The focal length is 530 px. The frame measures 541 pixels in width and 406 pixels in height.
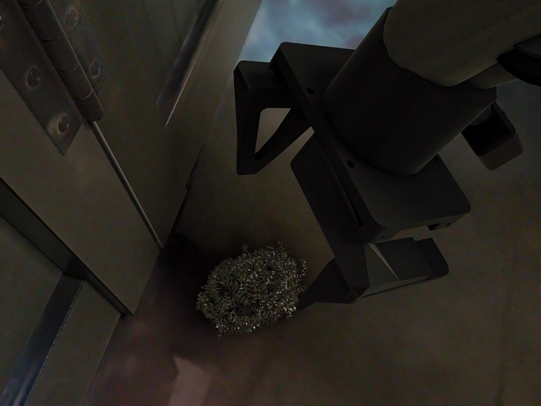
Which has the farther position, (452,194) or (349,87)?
(452,194)

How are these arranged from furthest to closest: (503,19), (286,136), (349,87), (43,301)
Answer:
(286,136)
(43,301)
(349,87)
(503,19)

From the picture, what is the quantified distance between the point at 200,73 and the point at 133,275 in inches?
5.78

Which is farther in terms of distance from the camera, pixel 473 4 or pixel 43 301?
pixel 43 301

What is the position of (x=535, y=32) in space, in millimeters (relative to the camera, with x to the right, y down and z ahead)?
(76, -49, 150)

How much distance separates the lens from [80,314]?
0.29 m

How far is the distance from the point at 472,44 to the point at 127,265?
0.23m

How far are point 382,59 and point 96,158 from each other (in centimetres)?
13.8

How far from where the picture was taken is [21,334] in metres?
0.26

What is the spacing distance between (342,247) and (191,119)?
0.19 metres

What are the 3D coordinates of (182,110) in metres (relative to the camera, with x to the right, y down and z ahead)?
(-0.059, -0.062, 0.351)

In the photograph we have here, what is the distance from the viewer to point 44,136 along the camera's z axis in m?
0.20

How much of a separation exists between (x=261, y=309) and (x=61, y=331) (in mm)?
126

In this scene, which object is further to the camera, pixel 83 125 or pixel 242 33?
pixel 242 33

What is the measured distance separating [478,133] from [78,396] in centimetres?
27.4

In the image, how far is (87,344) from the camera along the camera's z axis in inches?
12.16

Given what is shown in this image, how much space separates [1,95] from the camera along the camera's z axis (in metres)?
0.17

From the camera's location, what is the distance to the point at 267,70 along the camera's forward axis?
0.912ft

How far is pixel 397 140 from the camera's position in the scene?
0.692ft

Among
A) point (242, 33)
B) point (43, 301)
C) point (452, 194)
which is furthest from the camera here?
point (242, 33)

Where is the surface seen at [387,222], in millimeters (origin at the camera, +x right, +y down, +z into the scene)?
(46, 8, 208)

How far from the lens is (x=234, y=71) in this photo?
27.2 cm

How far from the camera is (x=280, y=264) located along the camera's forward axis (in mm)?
353
